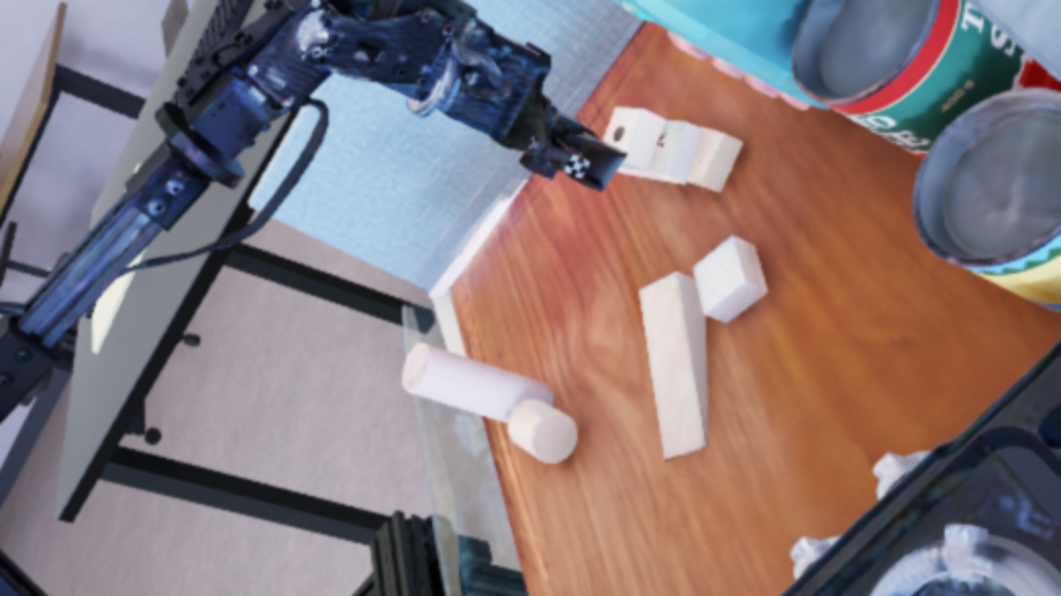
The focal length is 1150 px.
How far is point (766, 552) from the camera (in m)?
0.51
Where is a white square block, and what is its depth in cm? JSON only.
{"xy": [725, 294], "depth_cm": 55.9}
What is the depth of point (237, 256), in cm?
221.7
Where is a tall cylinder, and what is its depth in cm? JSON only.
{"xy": [490, 392], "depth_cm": 66.7}
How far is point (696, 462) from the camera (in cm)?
56.2
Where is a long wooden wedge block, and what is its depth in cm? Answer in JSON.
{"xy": [680, 366], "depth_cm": 58.0}
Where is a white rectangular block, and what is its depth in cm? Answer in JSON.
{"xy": [670, 164], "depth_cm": 61.0}
